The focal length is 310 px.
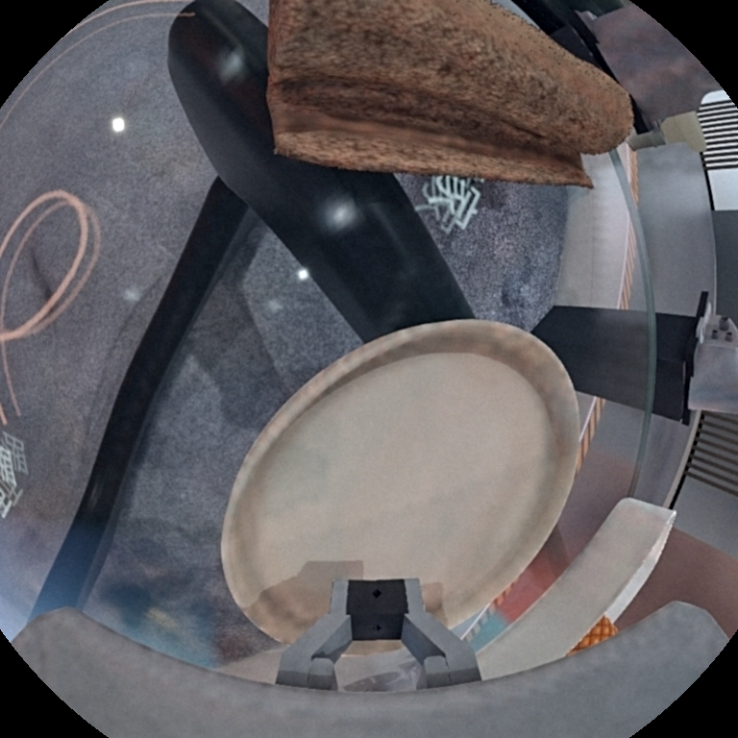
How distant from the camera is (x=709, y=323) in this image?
31.8cm

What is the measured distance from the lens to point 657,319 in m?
0.410

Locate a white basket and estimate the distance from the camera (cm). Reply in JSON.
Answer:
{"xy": [628, 554], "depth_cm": 19.9}

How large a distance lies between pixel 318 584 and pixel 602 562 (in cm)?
30.0

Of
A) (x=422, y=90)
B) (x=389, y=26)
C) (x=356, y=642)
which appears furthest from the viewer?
(x=356, y=642)

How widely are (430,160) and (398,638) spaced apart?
17.7cm

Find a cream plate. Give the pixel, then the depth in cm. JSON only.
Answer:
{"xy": [332, 488], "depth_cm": 11.9}

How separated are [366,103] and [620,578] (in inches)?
16.25

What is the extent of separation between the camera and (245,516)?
106 mm

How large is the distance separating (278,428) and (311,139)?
0.328 ft

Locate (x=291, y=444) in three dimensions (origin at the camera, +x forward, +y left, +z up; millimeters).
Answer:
(109, 28, -28)

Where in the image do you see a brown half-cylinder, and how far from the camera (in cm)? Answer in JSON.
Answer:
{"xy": [511, 103], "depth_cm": 8.9}

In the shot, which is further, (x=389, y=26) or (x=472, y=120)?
(x=472, y=120)

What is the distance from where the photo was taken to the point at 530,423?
156 millimetres

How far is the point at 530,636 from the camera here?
20.0 cm

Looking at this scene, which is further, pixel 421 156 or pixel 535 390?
pixel 535 390

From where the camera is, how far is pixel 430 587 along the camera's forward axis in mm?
155

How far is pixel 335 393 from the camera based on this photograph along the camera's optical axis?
112mm

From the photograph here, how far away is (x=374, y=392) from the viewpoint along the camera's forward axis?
0.118 metres

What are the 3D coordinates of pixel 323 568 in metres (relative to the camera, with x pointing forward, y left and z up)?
(0.125, 0.022, -0.094)
